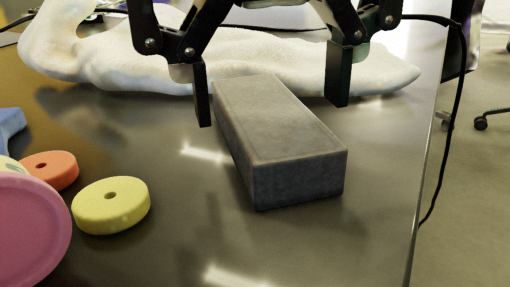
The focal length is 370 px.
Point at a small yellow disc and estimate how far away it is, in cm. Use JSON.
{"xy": [91, 211], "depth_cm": 17.9}
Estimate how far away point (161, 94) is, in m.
0.342
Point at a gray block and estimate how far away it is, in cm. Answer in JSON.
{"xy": [265, 154], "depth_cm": 18.3}
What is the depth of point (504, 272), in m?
1.054
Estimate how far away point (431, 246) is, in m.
1.150
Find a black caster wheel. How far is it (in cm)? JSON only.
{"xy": [482, 122], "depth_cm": 176.9}
